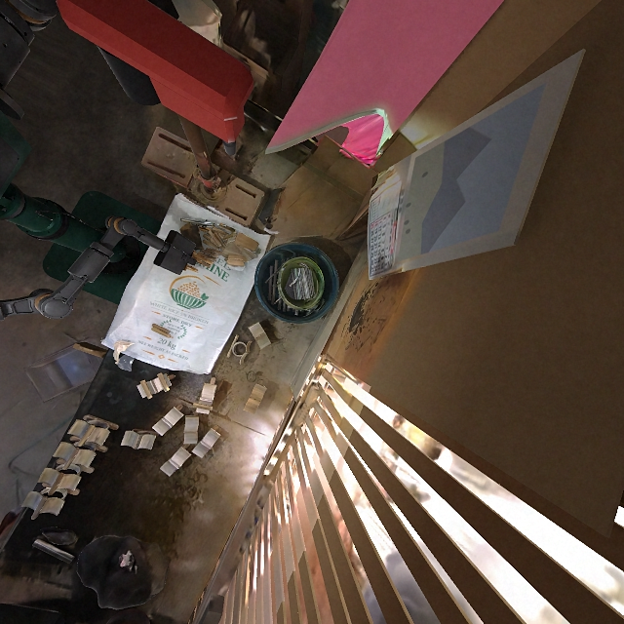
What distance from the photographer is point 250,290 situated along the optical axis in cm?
108.9

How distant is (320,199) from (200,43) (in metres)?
0.768

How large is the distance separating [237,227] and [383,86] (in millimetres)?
747

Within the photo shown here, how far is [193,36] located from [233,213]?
610 mm

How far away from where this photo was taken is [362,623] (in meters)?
0.357

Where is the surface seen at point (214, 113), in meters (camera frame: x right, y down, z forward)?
(-0.200, -0.408, 0.496)

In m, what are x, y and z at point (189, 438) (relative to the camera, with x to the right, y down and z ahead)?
(-0.501, 0.517, 0.987)

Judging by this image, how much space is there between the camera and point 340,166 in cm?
116.5

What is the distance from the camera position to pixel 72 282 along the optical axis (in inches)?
27.57

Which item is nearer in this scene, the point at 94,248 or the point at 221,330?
the point at 94,248

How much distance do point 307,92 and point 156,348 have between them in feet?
3.498

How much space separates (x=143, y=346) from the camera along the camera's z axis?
1.002 m

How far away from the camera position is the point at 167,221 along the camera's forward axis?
101.9cm

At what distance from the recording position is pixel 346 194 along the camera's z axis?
1.218 meters

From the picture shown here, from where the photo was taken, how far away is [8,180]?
60.8 cm

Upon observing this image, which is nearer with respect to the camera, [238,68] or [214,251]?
[238,68]

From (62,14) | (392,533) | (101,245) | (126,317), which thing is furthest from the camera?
(126,317)

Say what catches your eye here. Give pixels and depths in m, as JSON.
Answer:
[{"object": "red machine", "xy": [151, 65], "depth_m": 0.455}, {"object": "white sack", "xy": [209, 304], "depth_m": 1.062}, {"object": "pink sheet", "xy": [423, 36], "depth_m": 0.646}]
